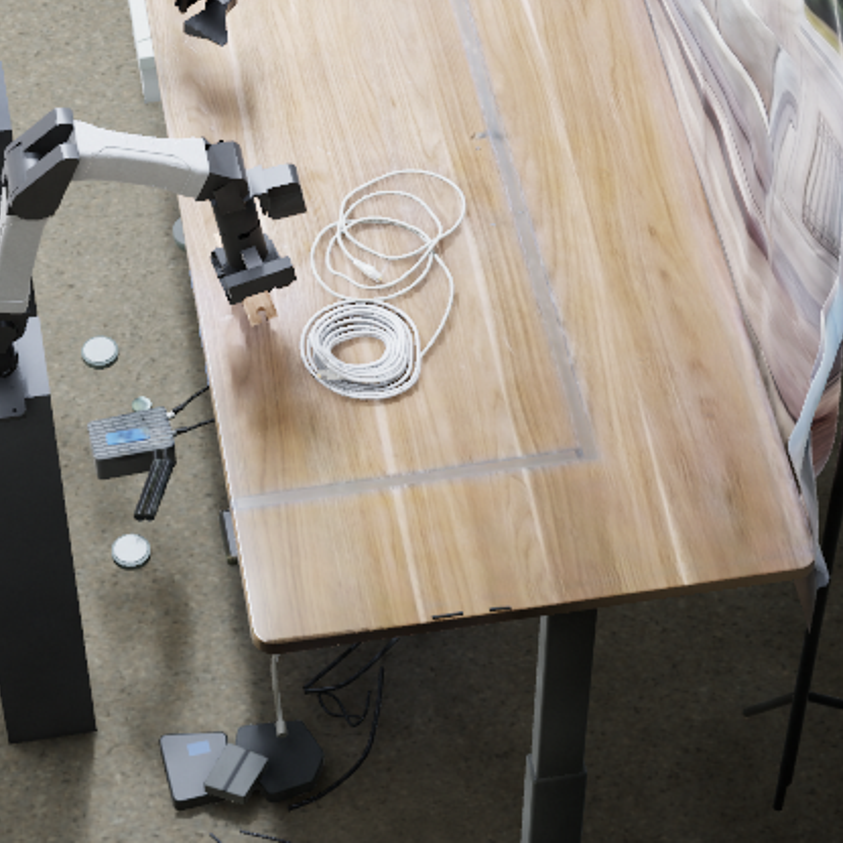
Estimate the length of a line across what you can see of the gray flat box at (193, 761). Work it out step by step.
Real span ~ 12.2 cm
Edges: (192, 733), (196, 808)
Span in pixels = sqrt((196 - 192)**2 + (808 - 733)**2) = 75 px
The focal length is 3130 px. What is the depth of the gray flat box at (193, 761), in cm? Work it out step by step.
Depth = focal length * real span / span in pixels = 3130 * 12.2 / 75 = 509.1 cm
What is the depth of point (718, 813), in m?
4.821
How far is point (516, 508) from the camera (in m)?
4.124
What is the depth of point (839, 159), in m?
3.764
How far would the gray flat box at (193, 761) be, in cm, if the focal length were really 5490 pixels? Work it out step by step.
Depth = focal length * real span / span in pixels = 5490 * 12.2 / 75 = 893.0 cm
